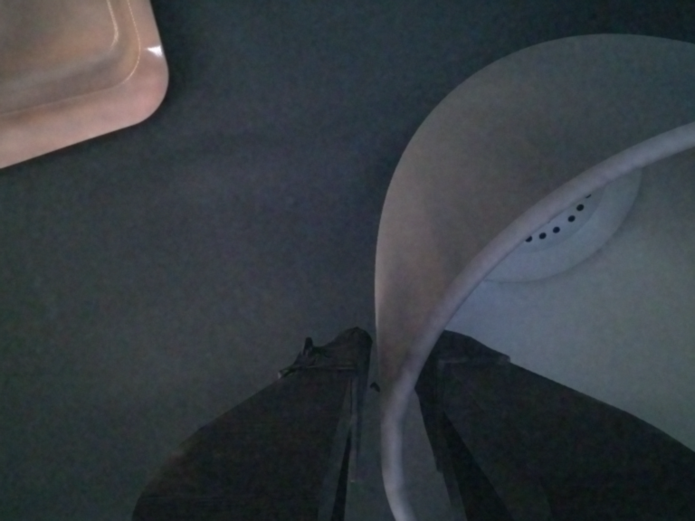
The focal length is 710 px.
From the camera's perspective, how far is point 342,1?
22.7cm

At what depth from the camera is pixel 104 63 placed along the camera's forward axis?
0.739 ft

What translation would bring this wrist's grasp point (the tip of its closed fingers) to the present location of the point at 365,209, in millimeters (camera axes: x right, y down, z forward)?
(-3, -36, 115)

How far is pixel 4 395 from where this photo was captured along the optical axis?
0.957 feet

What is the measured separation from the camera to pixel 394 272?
0.143 m

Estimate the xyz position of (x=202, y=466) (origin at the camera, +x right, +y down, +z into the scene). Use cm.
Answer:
(-1.7, 2.4, 8.1)

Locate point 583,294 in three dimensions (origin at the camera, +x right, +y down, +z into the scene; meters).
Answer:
(0.079, 0.011, 0.235)

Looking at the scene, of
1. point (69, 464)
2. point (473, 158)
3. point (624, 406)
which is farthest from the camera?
point (69, 464)

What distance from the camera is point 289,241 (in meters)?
0.270

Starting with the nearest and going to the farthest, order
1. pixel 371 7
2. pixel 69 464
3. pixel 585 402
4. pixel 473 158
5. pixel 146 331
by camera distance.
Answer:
pixel 585 402
pixel 473 158
pixel 371 7
pixel 146 331
pixel 69 464

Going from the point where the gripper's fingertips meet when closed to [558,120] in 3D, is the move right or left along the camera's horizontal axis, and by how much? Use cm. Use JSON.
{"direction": "right", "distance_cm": 2.7}

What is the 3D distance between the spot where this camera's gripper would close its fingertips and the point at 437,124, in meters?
0.052

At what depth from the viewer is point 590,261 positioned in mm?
238

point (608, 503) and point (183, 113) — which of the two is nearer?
point (608, 503)

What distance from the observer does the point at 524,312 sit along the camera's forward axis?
0.774 feet

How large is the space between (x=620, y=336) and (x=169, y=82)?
16.8 cm

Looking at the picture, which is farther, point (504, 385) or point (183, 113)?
point (183, 113)

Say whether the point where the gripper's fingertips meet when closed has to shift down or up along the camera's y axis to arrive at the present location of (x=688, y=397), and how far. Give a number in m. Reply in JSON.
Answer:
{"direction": "down", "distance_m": 0.022}

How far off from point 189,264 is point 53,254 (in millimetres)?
49

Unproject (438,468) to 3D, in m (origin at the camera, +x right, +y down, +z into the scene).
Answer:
(0.017, 0.038, 0.130)

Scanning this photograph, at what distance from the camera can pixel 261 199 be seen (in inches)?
10.22

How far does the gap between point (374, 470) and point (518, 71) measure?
0.236 meters

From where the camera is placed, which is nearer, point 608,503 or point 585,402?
point 608,503

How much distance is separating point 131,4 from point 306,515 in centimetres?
18.0

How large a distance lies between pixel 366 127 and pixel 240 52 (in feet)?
0.165

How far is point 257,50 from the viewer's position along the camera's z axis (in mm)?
232
